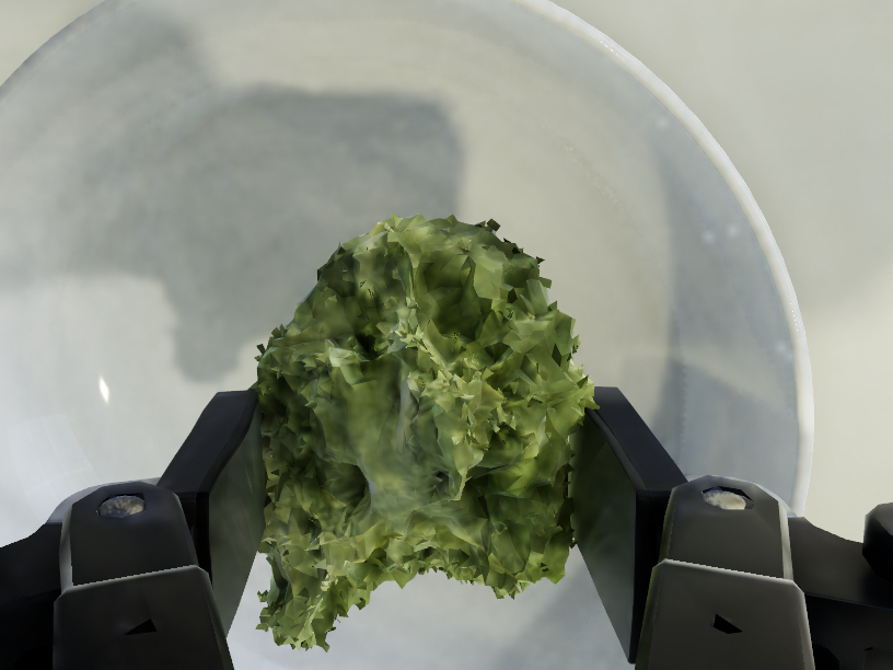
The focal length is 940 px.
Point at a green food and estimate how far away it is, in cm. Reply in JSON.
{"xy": [397, 438], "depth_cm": 12.5}
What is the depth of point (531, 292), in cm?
13.6
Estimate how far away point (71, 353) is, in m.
0.23
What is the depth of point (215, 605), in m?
0.07
